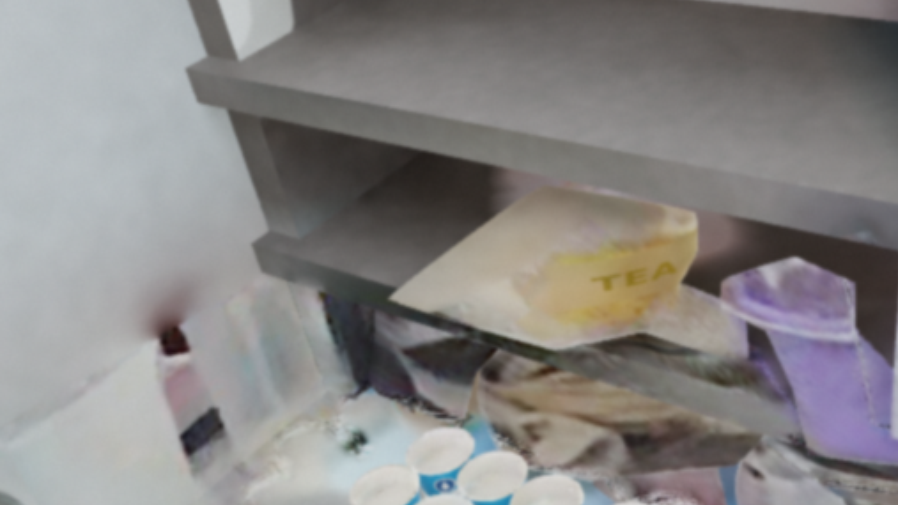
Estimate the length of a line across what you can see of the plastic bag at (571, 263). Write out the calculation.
True span: about 14.4 cm
Endpoints: (567, 347), (576, 189)
Span in pixels = sqrt((576 - 567)^2 + (347 - 189)^2) = 158 px
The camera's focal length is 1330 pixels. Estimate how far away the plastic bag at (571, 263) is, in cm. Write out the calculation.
Distance = focal length * true span / span in pixels = 1330 * 14.4 / 158 = 121.2 cm
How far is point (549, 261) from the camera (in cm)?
118.8
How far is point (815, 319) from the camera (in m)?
1.038
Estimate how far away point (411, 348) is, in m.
1.488
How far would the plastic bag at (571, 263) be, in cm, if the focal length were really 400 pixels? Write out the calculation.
Distance = focal length * true span / span in pixels = 400 * 14.4 / 158 = 36.5 cm
